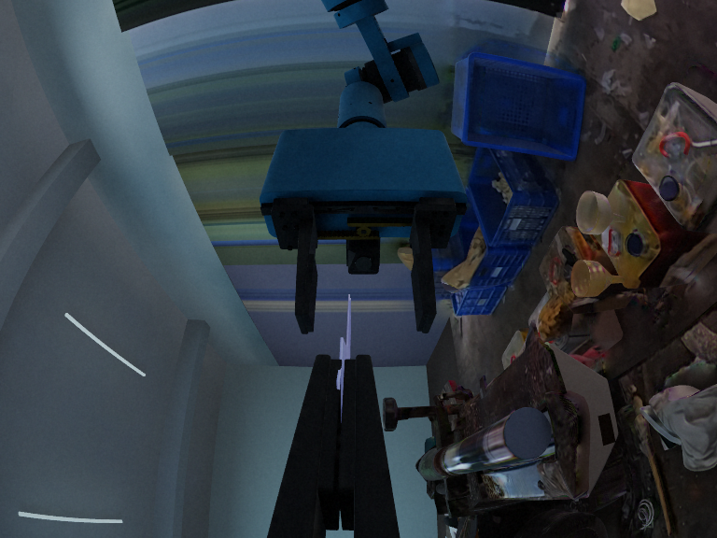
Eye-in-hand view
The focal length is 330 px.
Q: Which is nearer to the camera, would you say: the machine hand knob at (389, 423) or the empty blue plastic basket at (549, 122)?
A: the machine hand knob
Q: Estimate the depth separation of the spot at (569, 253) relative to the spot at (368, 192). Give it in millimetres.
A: 701 mm
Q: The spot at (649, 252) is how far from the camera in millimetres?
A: 572 mm
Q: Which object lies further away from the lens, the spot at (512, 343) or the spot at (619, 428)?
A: the spot at (512, 343)
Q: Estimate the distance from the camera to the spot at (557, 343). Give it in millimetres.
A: 1035 mm
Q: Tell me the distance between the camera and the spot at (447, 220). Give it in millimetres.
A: 212 mm
